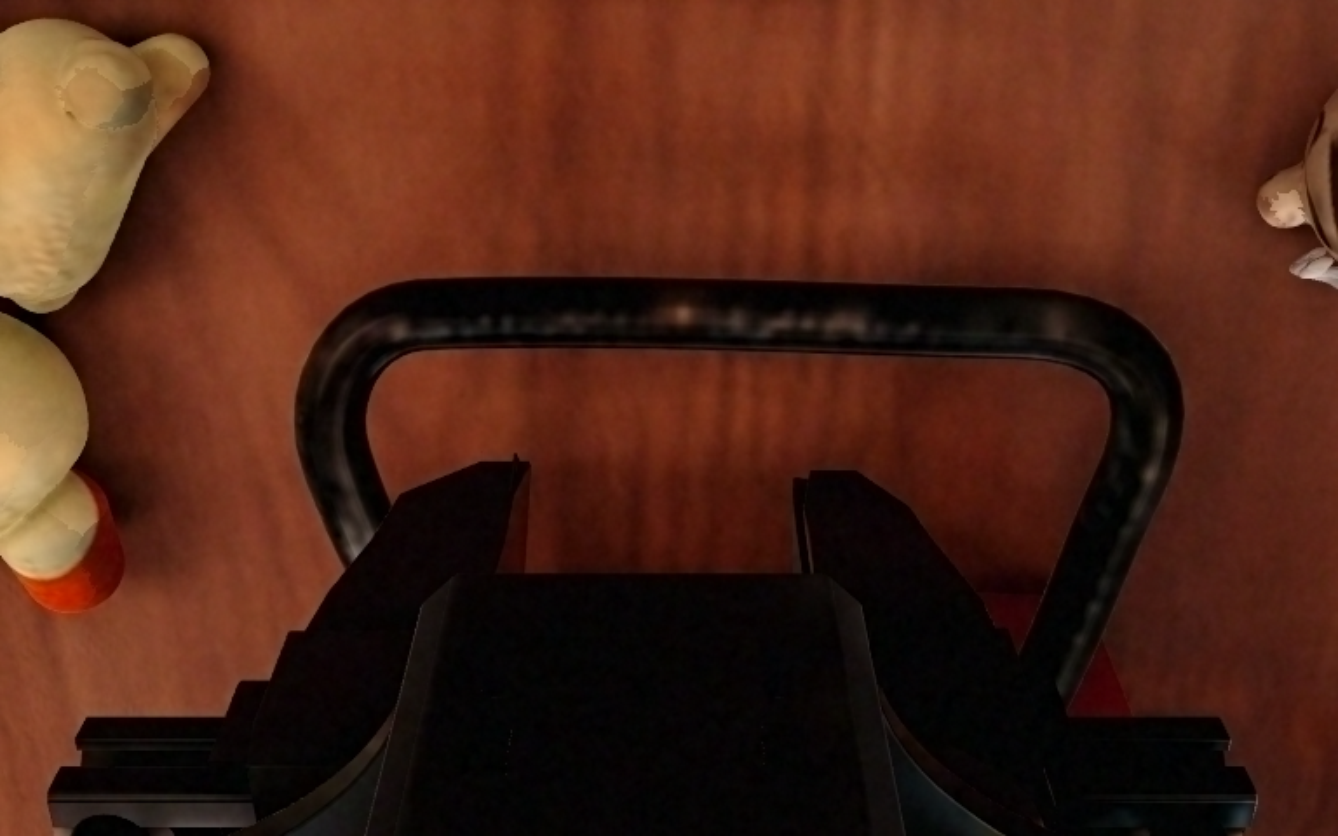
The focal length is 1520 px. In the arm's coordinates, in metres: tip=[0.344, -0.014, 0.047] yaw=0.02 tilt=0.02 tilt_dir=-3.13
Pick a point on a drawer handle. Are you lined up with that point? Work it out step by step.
Drawer handle: at (1096, 566)
Going straight down, the gripper lands at: (664, 344)
Error right in the image ≈ 0.052 m
Error up in the image ≈ -0.009 m
Image right, in the arm's axes = (cos(yaw), sin(yaw)) = (cos(0.02), sin(0.02)) = (1.000, 0.020)
Image up, in the arm's axes = (-sin(yaw), cos(yaw)) = (-0.020, 1.000)
Move = error right · image right + error up · image up = 0.052 · (1.000, 0.020) + (-0.009) · (-0.020, 1.000) = (0.052, -0.008) m
Goal = tip + move = (0.344, -0.014) + (0.052, -0.008) = (0.396, -0.022) m
Length of the move = √(0.052² + (-0.008)²) = 0.053 m
Lined up (within 0.02 m)? 0.053 ≥ 0.02, so no
